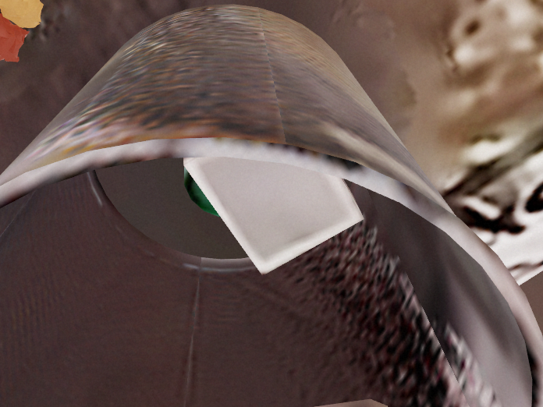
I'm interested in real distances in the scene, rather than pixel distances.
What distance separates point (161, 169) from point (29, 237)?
60 mm

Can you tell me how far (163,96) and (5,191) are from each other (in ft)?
0.102

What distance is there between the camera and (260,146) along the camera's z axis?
8.4 cm

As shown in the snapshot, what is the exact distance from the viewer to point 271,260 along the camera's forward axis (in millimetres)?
204

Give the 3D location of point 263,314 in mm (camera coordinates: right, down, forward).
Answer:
(-2, 33, 206)

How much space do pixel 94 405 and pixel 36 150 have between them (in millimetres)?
83

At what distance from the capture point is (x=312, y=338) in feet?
0.623

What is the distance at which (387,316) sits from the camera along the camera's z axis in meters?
0.171

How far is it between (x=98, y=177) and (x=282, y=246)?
2.47 inches

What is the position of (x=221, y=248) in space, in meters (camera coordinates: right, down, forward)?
(-0.017, 0.015, 0.230)

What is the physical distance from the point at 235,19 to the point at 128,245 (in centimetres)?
8.3

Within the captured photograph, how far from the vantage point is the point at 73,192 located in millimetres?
196

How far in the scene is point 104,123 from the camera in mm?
100

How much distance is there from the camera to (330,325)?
0.620ft

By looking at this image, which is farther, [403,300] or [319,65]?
[403,300]

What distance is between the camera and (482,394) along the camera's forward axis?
0.125m

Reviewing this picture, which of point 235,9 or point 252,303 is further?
point 252,303

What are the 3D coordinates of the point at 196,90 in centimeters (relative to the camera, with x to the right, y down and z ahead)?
(-1.2, -1.8, 10.8)

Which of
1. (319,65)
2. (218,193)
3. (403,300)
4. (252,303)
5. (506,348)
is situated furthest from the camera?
(252,303)

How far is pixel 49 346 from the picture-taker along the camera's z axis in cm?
16.3

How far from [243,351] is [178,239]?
5.0 centimetres

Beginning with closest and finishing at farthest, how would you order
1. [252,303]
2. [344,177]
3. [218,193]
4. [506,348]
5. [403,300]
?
1. [344,177]
2. [506,348]
3. [403,300]
4. [218,193]
5. [252,303]

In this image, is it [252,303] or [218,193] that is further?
[252,303]
